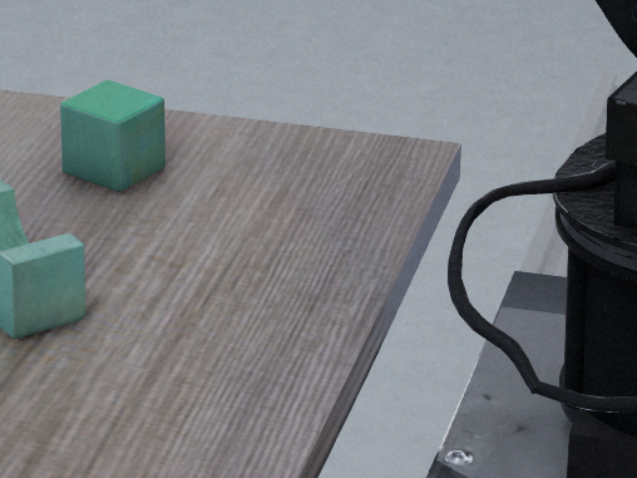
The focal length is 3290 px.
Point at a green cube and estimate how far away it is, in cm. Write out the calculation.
Position in the image: (98, 141)
Endpoints: (61, 136), (165, 136)
Span in pixels = 165 − 61 = 104 px
Real span ≈ 4.0 cm
Depth = focal length × real span ÷ span in pixels = 3290 × 4.0 ÷ 104 = 126.5 cm
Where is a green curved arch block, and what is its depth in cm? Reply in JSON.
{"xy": [24, 287], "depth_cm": 113.1}
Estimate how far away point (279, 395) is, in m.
1.10
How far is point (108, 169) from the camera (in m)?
1.24
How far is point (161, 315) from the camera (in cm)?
115.4
